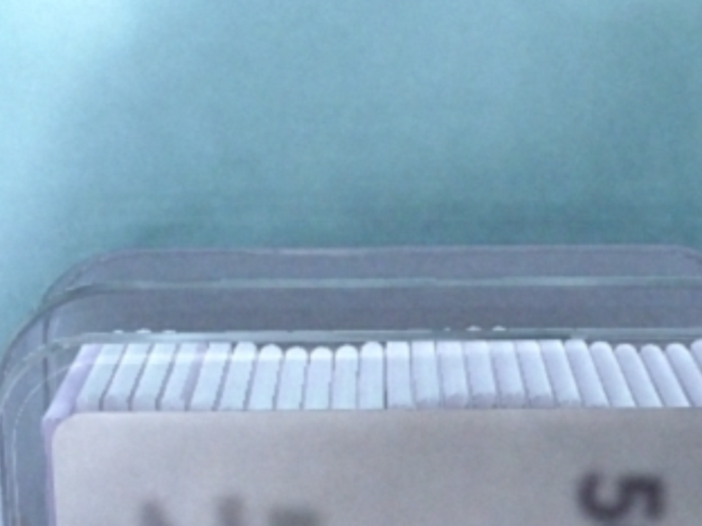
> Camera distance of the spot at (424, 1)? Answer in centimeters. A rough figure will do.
The spot at (424, 1) is at a depth of 16 cm.
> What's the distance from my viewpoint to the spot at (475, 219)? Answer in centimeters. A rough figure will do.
The range from the camera to the spot at (475, 219) is 16 cm.
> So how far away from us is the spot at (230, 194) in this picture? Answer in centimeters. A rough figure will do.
The distance from the camera to the spot at (230, 194) is 16 cm.
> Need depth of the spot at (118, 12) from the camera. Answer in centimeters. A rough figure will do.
The spot at (118, 12) has a depth from the camera of 16 cm.
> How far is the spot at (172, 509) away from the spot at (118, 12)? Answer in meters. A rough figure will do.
As the crow flies, the spot at (172, 509) to the spot at (118, 12) is 0.05 m.
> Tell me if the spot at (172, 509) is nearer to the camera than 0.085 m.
No
